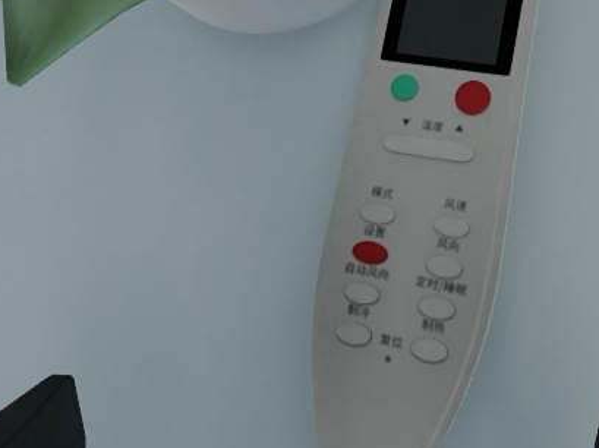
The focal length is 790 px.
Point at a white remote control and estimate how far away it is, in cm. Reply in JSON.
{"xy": [393, 303], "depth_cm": 17.7}
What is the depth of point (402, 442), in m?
0.17
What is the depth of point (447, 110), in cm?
18.4
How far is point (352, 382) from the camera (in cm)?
17.5
